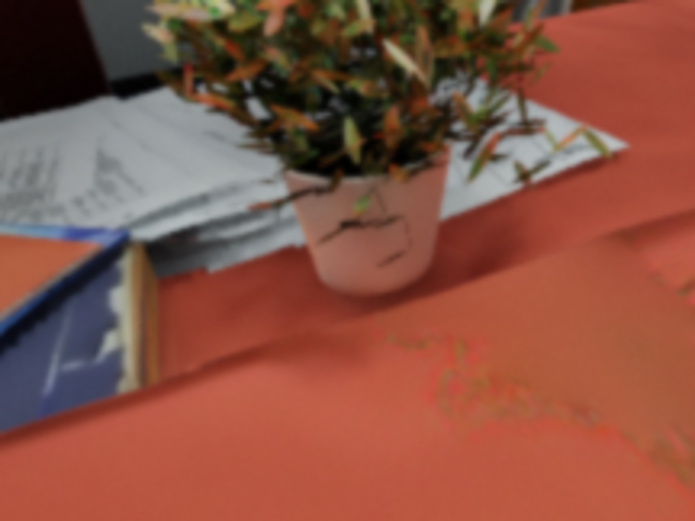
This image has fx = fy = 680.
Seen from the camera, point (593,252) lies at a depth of 344 mm.
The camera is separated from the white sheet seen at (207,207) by 555 mm.
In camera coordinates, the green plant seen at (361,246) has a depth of 419 mm.
